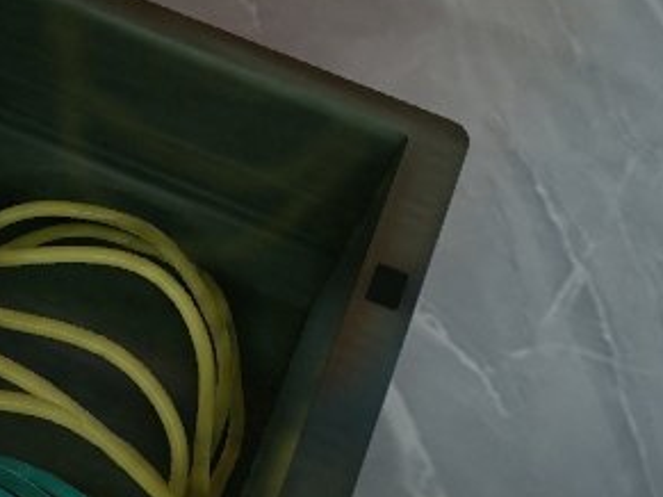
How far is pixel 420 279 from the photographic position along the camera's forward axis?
0.666ft

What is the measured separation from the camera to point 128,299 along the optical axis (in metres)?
0.274

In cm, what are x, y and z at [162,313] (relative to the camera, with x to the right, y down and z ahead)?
(-3.6, 1.4, 27.4)

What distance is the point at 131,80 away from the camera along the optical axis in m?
0.226

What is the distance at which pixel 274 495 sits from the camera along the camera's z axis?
19.0 centimetres

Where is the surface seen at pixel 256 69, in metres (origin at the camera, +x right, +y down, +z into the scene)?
(-0.013, -0.030, 0.213)

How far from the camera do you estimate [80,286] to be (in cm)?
27.3

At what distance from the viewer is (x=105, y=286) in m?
0.274

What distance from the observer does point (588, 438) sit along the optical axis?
284 mm

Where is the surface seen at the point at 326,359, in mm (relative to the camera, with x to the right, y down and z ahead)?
(-1, 17, 196)

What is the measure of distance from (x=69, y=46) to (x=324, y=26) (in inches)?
4.13

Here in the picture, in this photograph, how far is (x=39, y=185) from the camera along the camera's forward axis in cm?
27.2

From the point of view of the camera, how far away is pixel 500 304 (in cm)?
29.3

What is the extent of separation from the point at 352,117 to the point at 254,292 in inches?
2.96

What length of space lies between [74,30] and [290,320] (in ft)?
0.287
